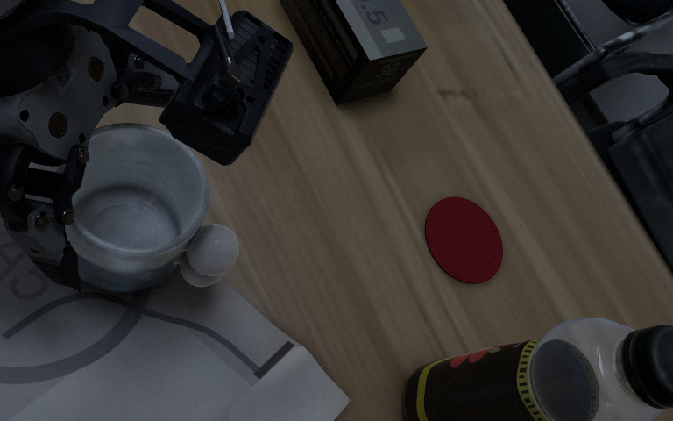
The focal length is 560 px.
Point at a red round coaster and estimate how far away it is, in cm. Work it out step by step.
Position in the image: (473, 248)
Opposite edges: (431, 207), (495, 272)
Size in the image = √((495 - 431)² + (272 - 207)²) = 91 px
Actual size ≈ 9.1 cm
Depth = focal length · actual size / size in the image = 560 · 9.1 / 91 = 56.0 cm
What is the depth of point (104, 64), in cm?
29.7
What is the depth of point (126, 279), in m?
0.374
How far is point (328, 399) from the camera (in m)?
0.438
